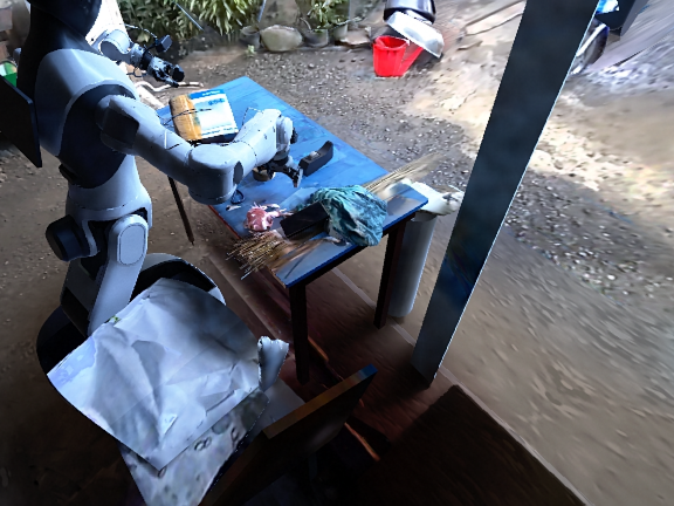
In terms of depth, which comes first from the camera: the black tape dispenser @ (x=311, y=163) or the white crumpled sheet @ (x=152, y=382)? The white crumpled sheet.
depth from camera for the black smartphone @ (x=298, y=223) 1.36 m.
how far is the black tape dispenser @ (x=311, y=163) from the spotted grey sheet @ (x=176, y=490) in real life 1.10 m.
How far from the camera would you say the chair @ (x=297, y=431) is? 1.02 m.
